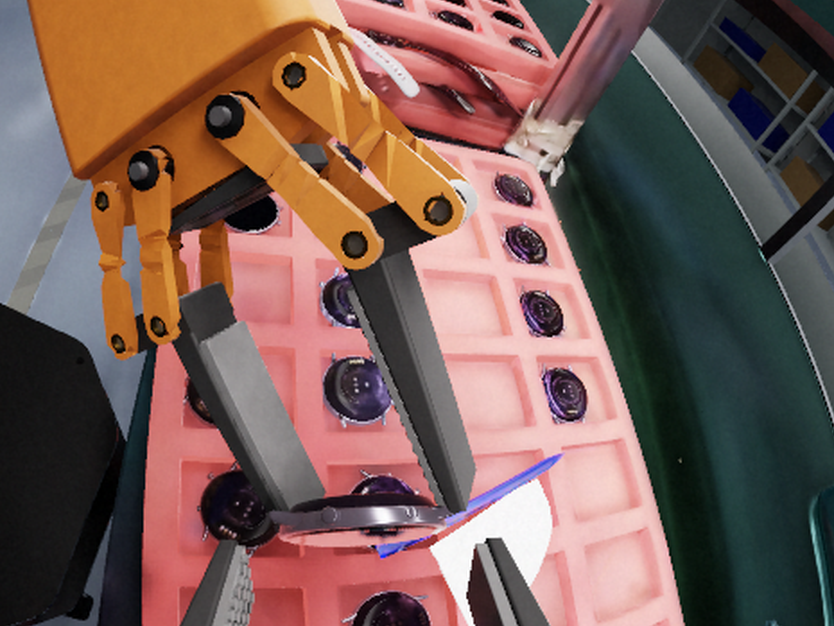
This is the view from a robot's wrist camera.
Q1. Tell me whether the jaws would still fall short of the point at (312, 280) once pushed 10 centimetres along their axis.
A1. yes

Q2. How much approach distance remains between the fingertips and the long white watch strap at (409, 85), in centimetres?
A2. 33.8 centimetres

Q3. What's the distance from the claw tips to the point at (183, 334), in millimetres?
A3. 79 millimetres

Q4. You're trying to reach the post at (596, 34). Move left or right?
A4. right

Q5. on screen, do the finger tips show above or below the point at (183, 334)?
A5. below

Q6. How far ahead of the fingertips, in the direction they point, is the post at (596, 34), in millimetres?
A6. 286 millimetres

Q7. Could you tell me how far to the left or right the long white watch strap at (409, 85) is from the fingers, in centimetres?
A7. right: 5.1 centimetres

